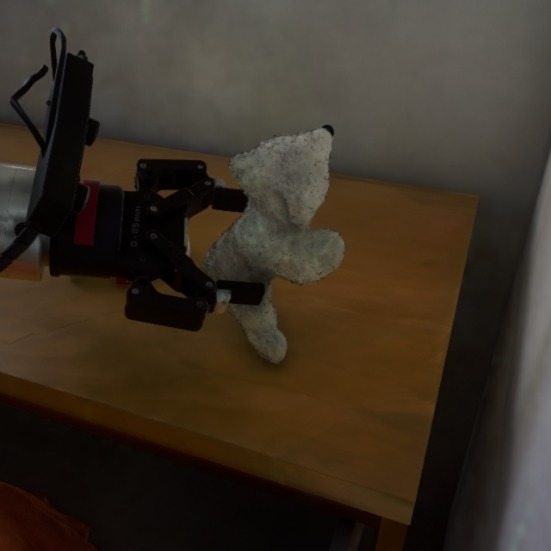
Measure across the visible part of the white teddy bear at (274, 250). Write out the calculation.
Actual span ≈ 17.8 cm
Opposite edges: (251, 343), (306, 130)
Apparent span = √((306 − 251)² + (343 − 130)²) = 220 px
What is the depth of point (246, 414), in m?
0.510
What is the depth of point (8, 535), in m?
0.536
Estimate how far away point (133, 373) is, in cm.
55.3
